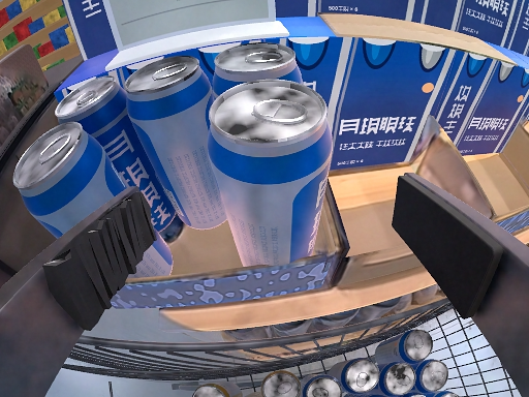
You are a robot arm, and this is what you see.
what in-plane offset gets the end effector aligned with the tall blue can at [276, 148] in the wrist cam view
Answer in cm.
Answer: Right by 0.2 cm, up by 1.5 cm
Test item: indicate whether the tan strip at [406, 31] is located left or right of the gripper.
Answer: Right
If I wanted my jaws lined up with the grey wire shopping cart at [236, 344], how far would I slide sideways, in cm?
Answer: Left by 2.6 cm
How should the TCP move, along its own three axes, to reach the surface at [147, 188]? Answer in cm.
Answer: Left by 10.9 cm, down by 3.8 cm, forward by 12.5 cm
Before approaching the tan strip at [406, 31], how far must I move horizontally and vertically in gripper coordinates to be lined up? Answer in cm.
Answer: Right by 13.5 cm, up by 11.5 cm
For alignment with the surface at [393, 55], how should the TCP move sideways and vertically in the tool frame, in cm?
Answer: Right by 11.3 cm, up by 8.3 cm
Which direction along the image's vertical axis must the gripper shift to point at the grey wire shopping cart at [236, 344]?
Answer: Down
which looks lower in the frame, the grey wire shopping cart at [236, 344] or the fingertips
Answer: The grey wire shopping cart at [236, 344]
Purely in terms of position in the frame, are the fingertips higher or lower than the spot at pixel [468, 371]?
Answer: Higher
